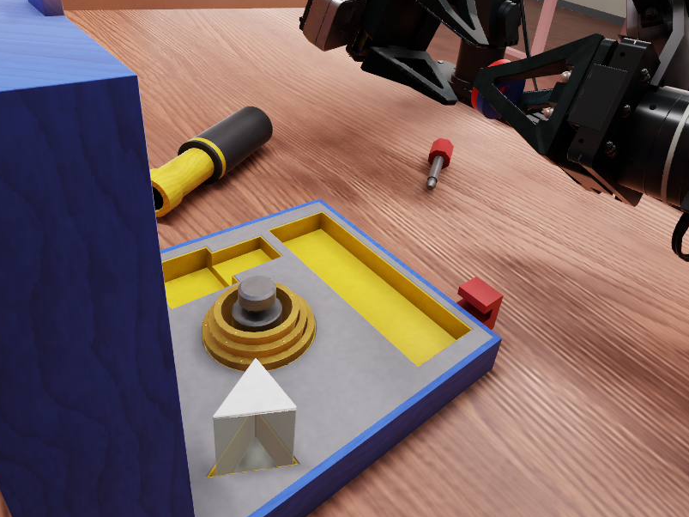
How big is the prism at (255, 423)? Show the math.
Real size ≈ 4.5 cm
Edge pixels: (251, 362), (258, 469)
Apparent size = √((258 − 251)² + (469 − 362)²) = 107 px
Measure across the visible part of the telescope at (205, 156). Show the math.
Real size ≈ 4.0 cm
Edge pixels: (193, 137), (219, 178)
Apparent size = √((219 − 193)² + (178 − 137)²) = 49 px
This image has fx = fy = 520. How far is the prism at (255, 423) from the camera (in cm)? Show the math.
Depth = focal length × real size ÷ apparent size = 520 × 4.5 ÷ 107 = 21.9 cm
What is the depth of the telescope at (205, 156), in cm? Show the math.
Depth = focal length × real size ÷ apparent size = 520 × 4.0 ÷ 49 = 42.4 cm
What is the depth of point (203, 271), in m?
0.340
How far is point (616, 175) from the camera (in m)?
0.276
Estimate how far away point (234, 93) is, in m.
0.634
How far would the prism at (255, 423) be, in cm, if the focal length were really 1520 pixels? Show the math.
Depth = focal length × real size ÷ apparent size = 1520 × 4.5 ÷ 107 = 63.9 cm
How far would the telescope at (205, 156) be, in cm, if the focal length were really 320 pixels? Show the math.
Depth = focal length × real size ÷ apparent size = 320 × 4.0 ÷ 49 = 26.1 cm
